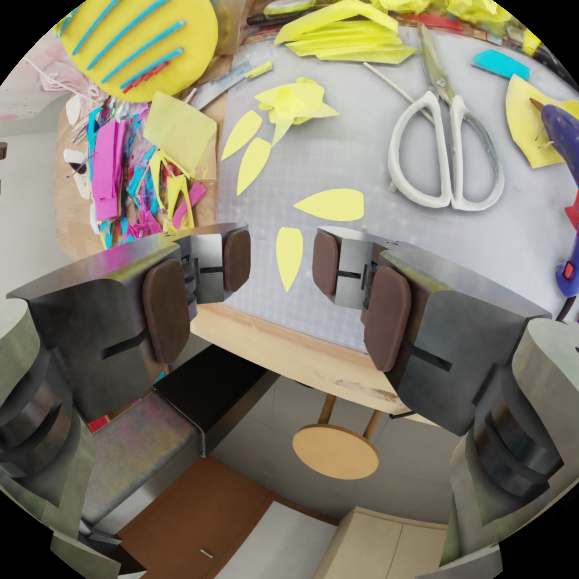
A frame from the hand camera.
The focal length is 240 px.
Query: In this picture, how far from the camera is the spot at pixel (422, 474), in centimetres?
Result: 106.9
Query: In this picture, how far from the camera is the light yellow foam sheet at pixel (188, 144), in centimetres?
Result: 21.9
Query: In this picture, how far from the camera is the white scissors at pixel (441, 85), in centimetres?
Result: 10.5
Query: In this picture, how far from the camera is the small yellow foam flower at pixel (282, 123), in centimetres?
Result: 15.3
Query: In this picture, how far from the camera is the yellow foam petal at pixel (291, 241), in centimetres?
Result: 20.8
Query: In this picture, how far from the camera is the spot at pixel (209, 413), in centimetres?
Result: 36.7
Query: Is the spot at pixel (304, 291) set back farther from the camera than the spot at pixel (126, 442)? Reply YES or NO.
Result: NO
